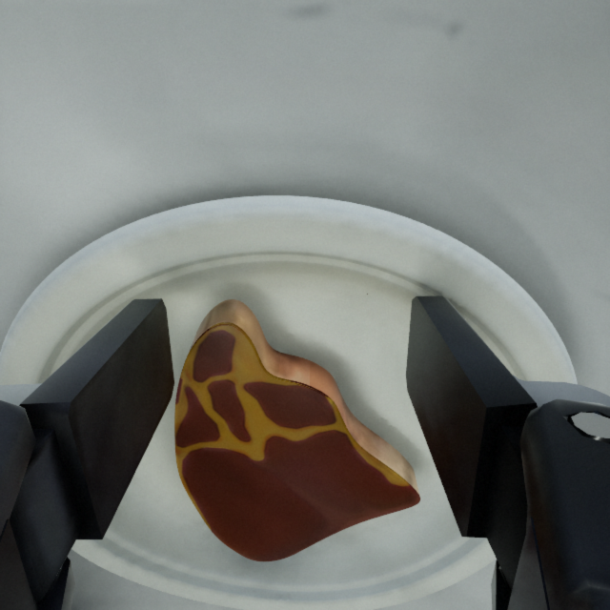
Input: gripper to the toy steak move?? left right up down fwd back
In centimeters, please.
Output: right: 0.3cm, down: 4.8cm, forward: 1.4cm
Input: Which is more near to the fingers, the spot at pixel (188,22) or the spot at pixel (158,211)?
Output: the spot at pixel (158,211)
Input: am i left of the spot at pixel (187,187)
Answer yes or no.
Output: no
Input: Forward distance along the approach axis, fingertips to the spot at pixel (187,187)? In centimeters, please.
Output: around 1.5cm
Input: In the wrist cam, what up/down offset separates the end effector's pointing axis from the spot at pixel (187,187)? In centimeters, please.
Output: up: 2.9cm
